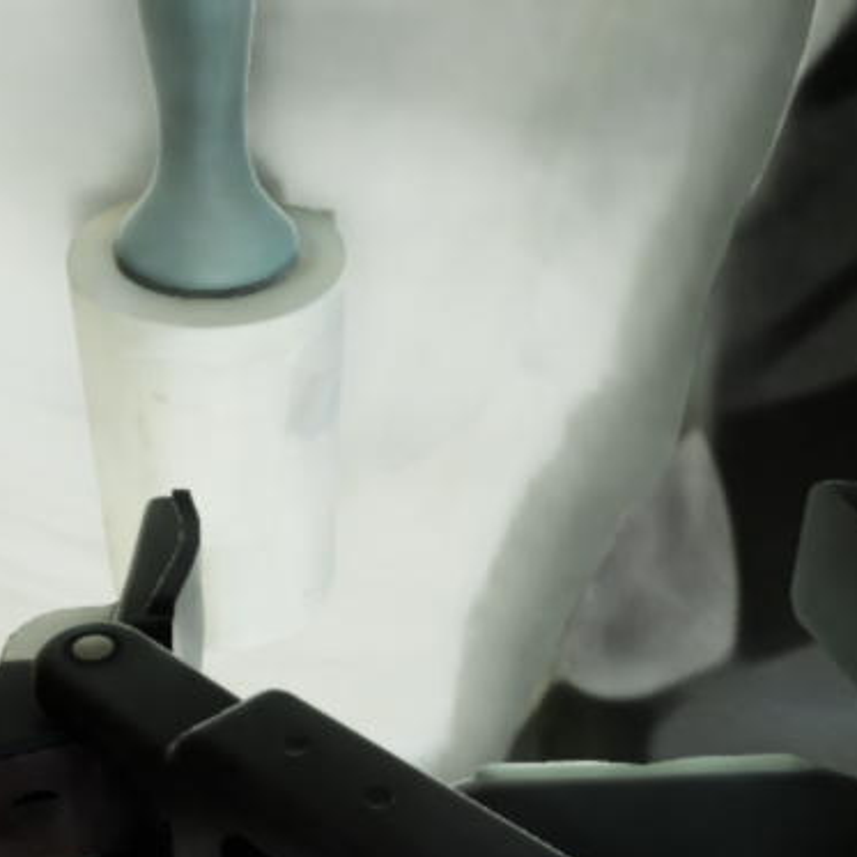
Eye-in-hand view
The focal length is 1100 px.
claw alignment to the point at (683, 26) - right: 2.0 inches, up: 2.8 inches
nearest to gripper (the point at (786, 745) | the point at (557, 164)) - the point at (557, 164)
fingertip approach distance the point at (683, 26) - 3.2 inches
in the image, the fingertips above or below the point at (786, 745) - above
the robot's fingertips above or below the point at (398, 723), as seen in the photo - above
